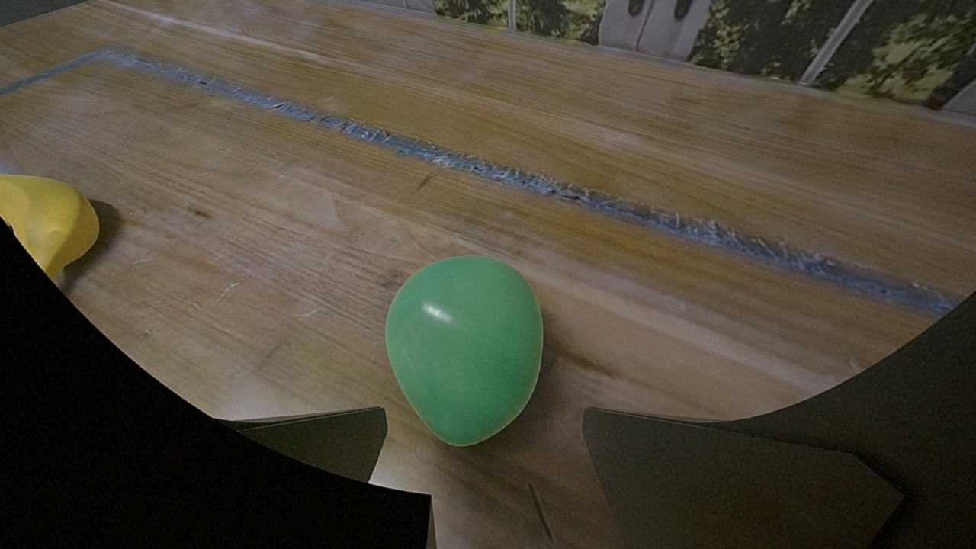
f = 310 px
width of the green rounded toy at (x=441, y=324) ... 0.063 metres
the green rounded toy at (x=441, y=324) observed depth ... 0.108 metres
